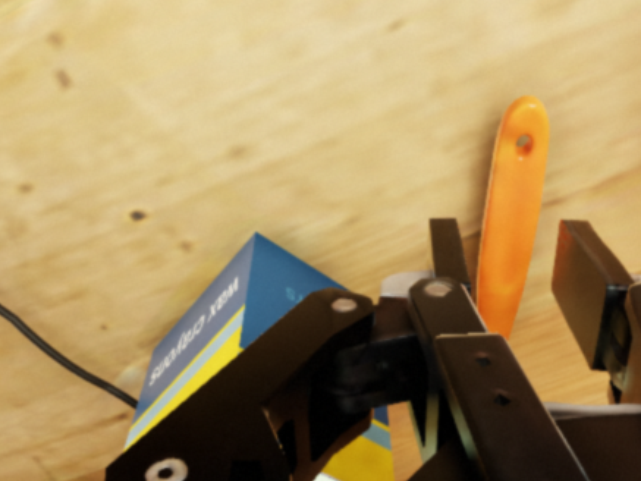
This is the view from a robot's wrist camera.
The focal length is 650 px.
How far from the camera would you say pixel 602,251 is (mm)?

143 mm.

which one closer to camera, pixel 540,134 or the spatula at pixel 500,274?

Pixel 540,134.

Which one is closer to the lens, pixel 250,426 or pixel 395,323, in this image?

Pixel 250,426.

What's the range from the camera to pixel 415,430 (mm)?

124 mm.

